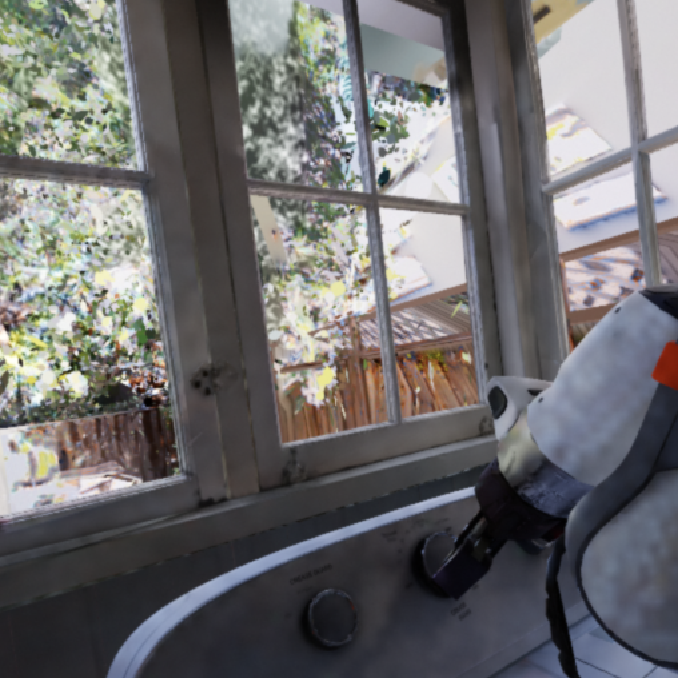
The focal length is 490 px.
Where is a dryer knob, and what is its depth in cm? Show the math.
Location: (330, 607)
Edges: (301, 620), (357, 620)
Span in pixels = 357 - 301 = 56 px
Physical span ≈ 5.4 cm
Depth = focal length * physical span / span in pixels = 490 * 5.4 / 56 = 47.2 cm
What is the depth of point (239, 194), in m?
0.756
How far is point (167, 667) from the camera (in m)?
0.405
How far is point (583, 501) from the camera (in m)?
0.255
